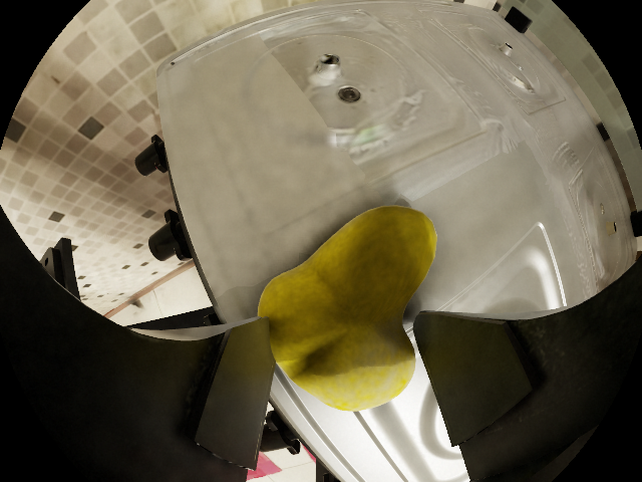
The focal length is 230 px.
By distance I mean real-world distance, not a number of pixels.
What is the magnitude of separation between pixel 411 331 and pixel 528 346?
78 millimetres

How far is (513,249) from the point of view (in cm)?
11.4

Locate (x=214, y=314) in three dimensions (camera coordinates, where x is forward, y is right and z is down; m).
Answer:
(0.147, -0.076, 0.053)

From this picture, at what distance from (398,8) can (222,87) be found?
8.60 inches

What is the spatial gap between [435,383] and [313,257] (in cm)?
7.6

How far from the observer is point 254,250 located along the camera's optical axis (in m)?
0.11

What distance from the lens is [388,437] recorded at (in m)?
0.10

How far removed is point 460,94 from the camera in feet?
0.43

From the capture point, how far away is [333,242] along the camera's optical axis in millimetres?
97

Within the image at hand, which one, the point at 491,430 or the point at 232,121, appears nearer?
the point at 491,430

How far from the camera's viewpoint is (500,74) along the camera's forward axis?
148mm

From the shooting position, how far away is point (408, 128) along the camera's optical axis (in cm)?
13.2

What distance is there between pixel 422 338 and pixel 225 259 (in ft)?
0.34

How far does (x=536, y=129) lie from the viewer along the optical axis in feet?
0.43

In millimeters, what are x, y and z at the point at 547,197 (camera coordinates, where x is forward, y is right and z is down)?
(123, 189, -36)

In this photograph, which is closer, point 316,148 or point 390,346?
point 390,346

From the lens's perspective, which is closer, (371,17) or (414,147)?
(414,147)
